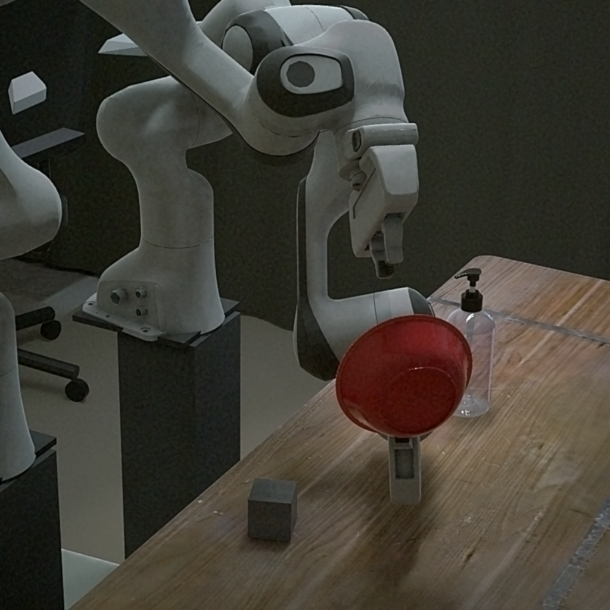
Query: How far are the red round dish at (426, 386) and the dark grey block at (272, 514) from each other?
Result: Roughly 0.29 m
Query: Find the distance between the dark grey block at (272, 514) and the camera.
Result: Roughly 2.02 m
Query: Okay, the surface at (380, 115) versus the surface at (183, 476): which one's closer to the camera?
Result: The surface at (380, 115)
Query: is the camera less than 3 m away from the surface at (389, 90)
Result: Yes
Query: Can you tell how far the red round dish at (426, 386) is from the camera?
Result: Roughly 1.87 m
